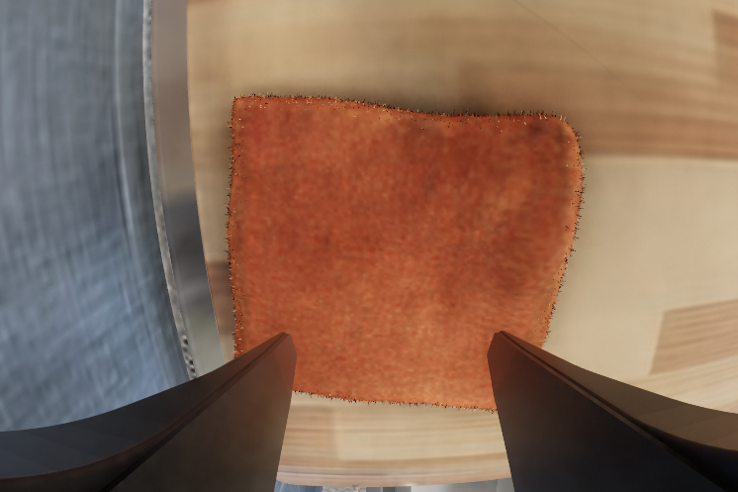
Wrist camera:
Query: In this image, how far are the gripper's fingertips from the folded orange towel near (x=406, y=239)? Round it. Spell it out.
Result: Three centimetres
Query: I need the approach-axis distance from the fingertips to pixel (x=394, y=267). Round it. Spell it out.
Result: Three centimetres
Query: After a 4 centimetres push forward along its pointing axis, is the end effector still shy of pixel (x=374, y=266)?
Result: Nope
Query: distance from fingertips to pixel (x=405, y=281)? Round it. Spell it out.
Result: Three centimetres
